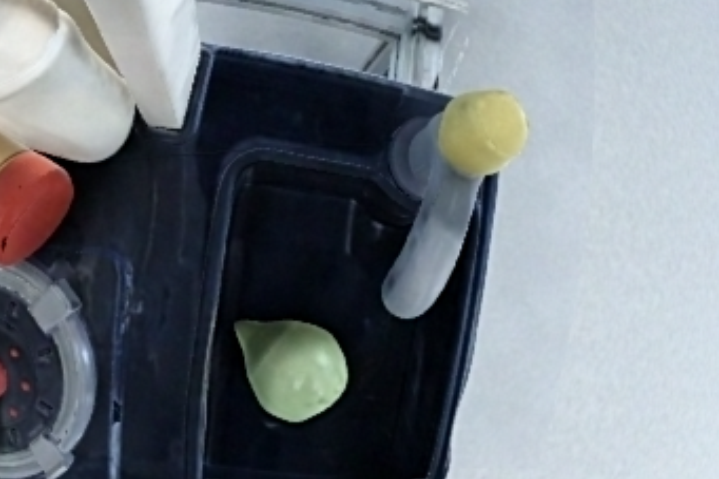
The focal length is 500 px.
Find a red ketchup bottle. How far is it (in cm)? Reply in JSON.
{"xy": [1, 220], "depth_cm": 11.5}
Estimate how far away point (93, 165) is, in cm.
15.2
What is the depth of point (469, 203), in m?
0.133
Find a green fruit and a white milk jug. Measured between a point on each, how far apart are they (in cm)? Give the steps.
Green fruit: at (289, 372), depth ~ 15.8 cm
White milk jug: at (57, 87), depth ~ 9.7 cm
Offset across the image ~ 8.9 cm
Depth offset = 15.8 - 9.7 = 6.1 cm
Total distance = sqrt(offset across the image**2 + depth offset**2) = sqrt(8.9**2 + 6.1**2) = 10.8 cm
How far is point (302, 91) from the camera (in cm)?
16.2
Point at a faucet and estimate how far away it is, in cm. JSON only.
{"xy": [454, 169], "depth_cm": 13.2}
